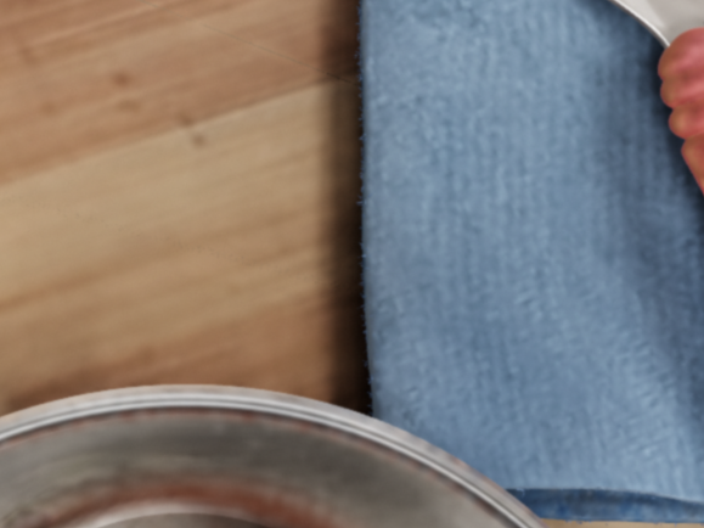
Prompt: depth from camera for the spot at <327, 335>
A: 16.6 cm B: 3.0 cm C: 9.4 cm D: 5.3 cm
Response: A: 16.6 cm

Prompt: How much distance separates the camera from the spot at <367, 121>?
A: 16.3 cm B: 30.5 cm
Response: A: 16.3 cm

Prompt: Let me know the depth of the spot at <366, 270>.
A: 16.1 cm B: 88.4 cm C: 28.4 cm D: 50.1 cm
Response: A: 16.1 cm

Prompt: what is distance of the spot at <170, 128> to the camera
A: 3.9 cm B: 16.4 cm C: 8.0 cm
Response: B: 16.4 cm

Prompt: What's the depth to the spot at <489, 427>?
A: 163.4 cm B: 75.4 cm C: 34.8 cm D: 16.0 cm
Response: D: 16.0 cm

